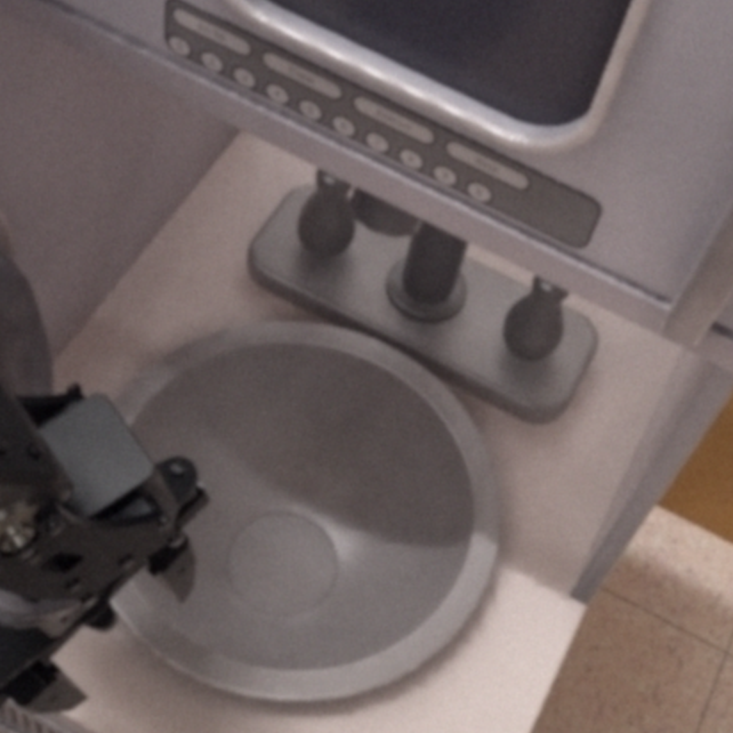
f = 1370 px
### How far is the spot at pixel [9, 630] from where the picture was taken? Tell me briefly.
Roughly 16.2 in from the viewpoint.

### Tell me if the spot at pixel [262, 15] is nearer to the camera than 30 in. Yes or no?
Yes

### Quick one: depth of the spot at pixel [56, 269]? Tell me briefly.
Close to 21.7 in.

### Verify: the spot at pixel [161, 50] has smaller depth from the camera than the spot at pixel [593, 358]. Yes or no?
Yes

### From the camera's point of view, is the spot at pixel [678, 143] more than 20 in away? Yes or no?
No

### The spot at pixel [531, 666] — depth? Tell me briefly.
I'd say 21.6 in.

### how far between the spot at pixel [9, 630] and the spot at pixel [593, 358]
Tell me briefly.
Around 12.0 in.

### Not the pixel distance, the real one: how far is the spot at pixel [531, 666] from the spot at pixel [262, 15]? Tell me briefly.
approx 11.7 in

